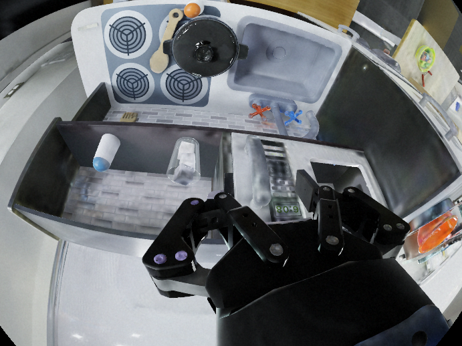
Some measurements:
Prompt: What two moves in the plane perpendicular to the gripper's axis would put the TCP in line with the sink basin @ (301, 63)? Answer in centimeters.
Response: right by 17.1; up by 17.5

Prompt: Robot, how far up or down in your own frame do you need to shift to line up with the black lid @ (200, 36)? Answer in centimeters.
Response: up by 17.9

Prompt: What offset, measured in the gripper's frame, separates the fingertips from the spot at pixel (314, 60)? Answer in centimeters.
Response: right by 20.6; up by 18.6; forward by 35.0

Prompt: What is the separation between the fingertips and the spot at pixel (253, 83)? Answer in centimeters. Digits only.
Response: 35.4

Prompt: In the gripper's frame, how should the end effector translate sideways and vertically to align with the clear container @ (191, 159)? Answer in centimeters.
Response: left by 8.1; down by 1.1

